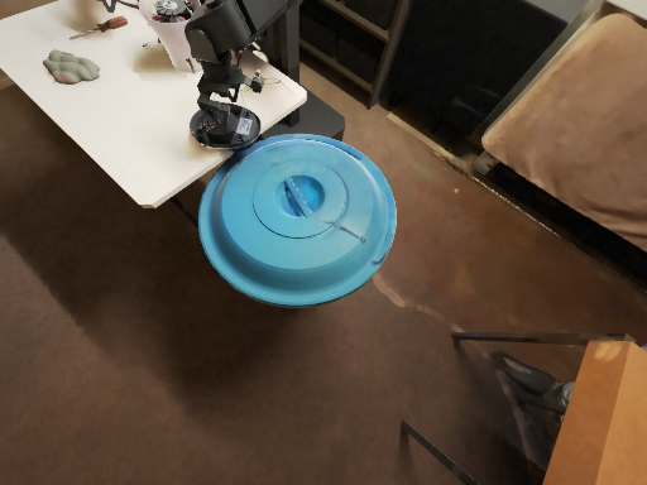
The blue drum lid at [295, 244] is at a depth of 58.0cm.
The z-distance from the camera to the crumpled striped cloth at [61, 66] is 66.9cm.
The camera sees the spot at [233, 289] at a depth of 132.4cm.
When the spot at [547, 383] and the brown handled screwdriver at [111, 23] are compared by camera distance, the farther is the spot at [547, 383].
